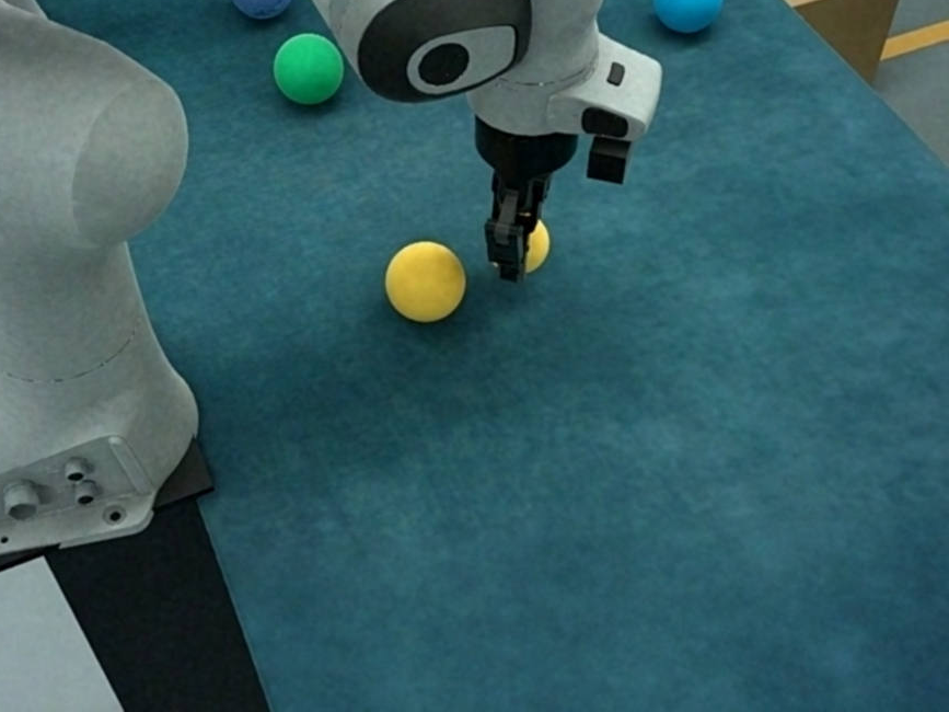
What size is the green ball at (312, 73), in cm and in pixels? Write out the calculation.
Real span ≈ 6.4 cm
Endpoints: (283, 43), (333, 94)
Span in the image = √((333 − 283)² + (94 − 43)²) = 71 px
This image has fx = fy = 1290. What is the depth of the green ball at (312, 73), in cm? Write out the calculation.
Depth = focal length × real span / span in the image = 1290 × 6.4 / 71 = 116.3 cm
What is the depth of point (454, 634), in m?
0.86
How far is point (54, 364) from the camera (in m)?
0.82
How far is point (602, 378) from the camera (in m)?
0.99
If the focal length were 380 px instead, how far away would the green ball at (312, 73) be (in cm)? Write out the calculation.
Depth = focal length × real span / span in the image = 380 × 6.4 / 71 = 34.3 cm
